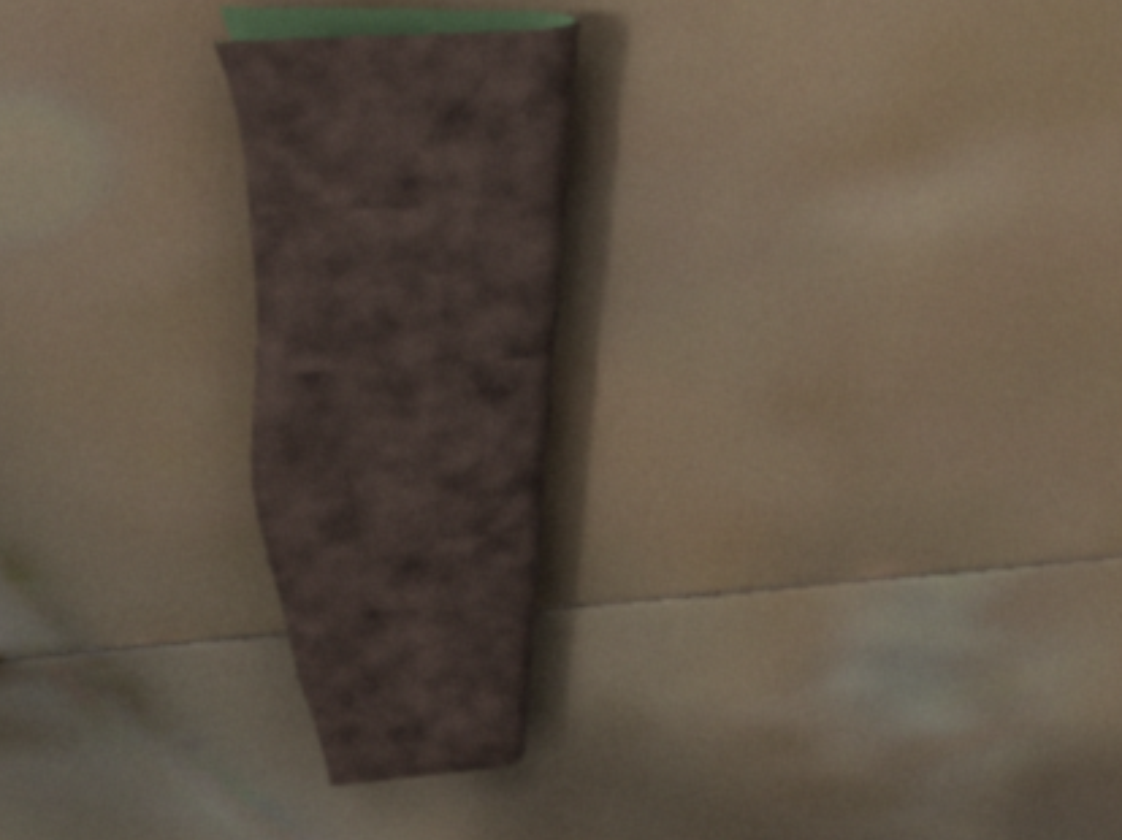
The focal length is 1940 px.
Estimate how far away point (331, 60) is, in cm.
10.7
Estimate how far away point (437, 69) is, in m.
0.108
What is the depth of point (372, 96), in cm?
10.9
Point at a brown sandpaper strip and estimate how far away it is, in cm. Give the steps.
Pixel: (445, 402)
Opposite edges: (255, 395), (549, 399)
Size in the image = √((549 − 255)² + (399 − 395)²) = 294 px
Real size ≈ 1.9 cm
Distance = focal length × real size / size in the image = 1940 × 1.9 / 294 = 12.5 cm
